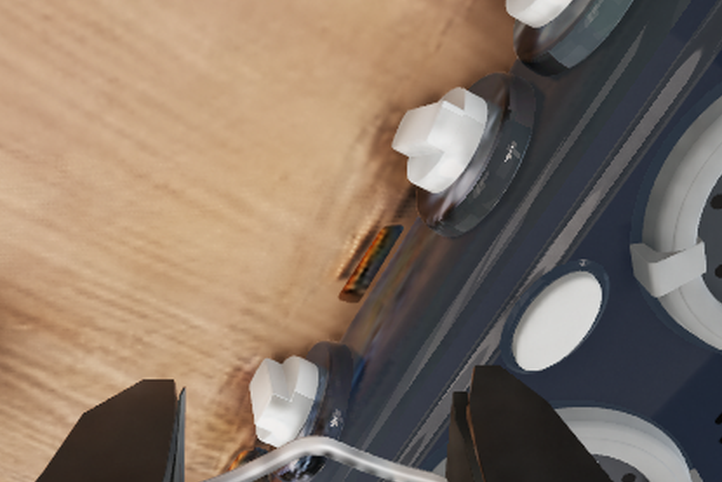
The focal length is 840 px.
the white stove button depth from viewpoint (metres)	0.204
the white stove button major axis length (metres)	0.028
